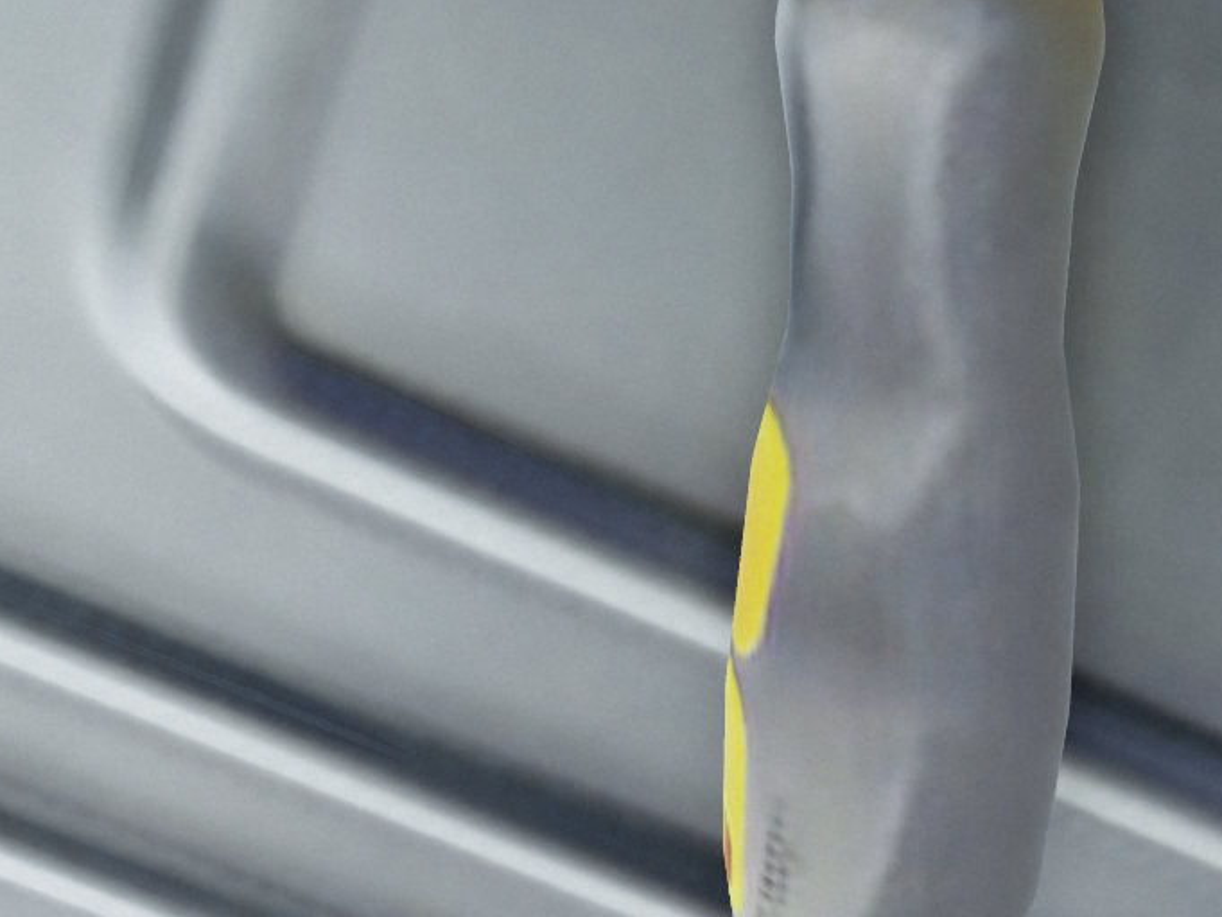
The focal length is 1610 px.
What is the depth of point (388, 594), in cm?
17.5
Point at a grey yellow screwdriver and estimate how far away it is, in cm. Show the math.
Position in the image: (883, 722)
Endpoints: (769, 394), (1070, 410)
Size in the image = √((1070 - 769)² + (410 - 394)²) = 301 px
True size ≈ 2.5 cm
Distance = focal length · true size / size in the image = 1610 · 2.5 / 301 = 13.4 cm
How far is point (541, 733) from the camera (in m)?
0.18
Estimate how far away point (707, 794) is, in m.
0.18
